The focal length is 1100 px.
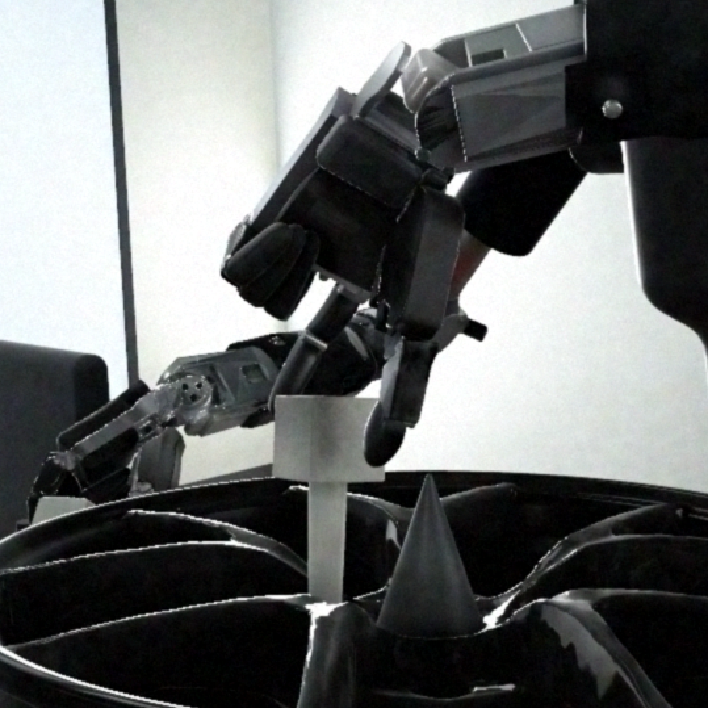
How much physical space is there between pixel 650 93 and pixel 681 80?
1.2cm

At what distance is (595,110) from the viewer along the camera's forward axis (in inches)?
17.37

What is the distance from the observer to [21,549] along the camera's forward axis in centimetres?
57.2

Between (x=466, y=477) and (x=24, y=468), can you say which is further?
(x=24, y=468)

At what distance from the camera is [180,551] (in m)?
0.547

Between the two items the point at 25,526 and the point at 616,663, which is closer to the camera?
the point at 616,663

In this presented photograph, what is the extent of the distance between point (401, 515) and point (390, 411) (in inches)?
6.59

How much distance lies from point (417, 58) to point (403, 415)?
0.154 meters

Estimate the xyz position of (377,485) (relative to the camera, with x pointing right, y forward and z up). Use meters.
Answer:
(0.016, 0.751, -0.090)

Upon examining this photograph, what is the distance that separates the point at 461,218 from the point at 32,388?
1297 millimetres

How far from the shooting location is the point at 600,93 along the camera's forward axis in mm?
437

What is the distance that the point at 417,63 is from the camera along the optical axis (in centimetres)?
46.6

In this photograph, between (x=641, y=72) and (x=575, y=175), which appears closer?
(x=641, y=72)

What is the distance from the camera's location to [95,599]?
53.4 centimetres

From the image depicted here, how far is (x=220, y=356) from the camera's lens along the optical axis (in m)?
0.925

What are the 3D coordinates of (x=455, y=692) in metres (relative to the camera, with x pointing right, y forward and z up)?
(0.046, 0.502, -0.155)

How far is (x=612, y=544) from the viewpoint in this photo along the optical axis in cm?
55.7

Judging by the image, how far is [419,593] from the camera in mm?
523

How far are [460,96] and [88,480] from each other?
0.534m

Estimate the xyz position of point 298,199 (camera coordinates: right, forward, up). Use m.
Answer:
(-0.025, 0.501, 0.071)

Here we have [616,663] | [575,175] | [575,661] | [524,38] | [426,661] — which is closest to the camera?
[616,663]

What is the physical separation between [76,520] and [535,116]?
0.350 metres

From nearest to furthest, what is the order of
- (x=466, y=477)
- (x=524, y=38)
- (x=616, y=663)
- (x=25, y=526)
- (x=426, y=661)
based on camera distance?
1. (x=616, y=663)
2. (x=524, y=38)
3. (x=426, y=661)
4. (x=466, y=477)
5. (x=25, y=526)
